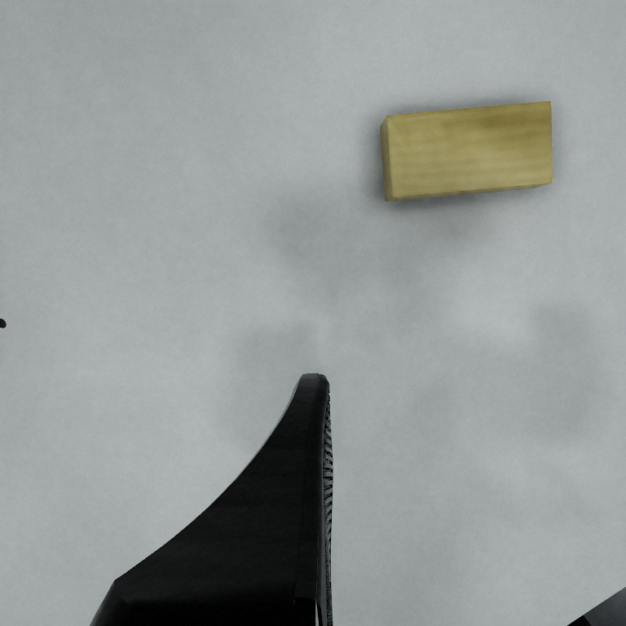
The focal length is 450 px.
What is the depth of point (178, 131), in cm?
16.7
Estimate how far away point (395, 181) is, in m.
0.16
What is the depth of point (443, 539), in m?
0.19
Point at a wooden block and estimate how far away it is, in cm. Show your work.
Position in the image: (483, 142)
Opposite edges: (382, 158), (552, 143)
Size in pixels = sqrt((552 - 382)^2 + (158 - 143)^2) = 171 px
True size ≈ 6.0 cm
Distance = focal length * true size / size in pixels = 450 * 6.0 / 171 = 15.8 cm
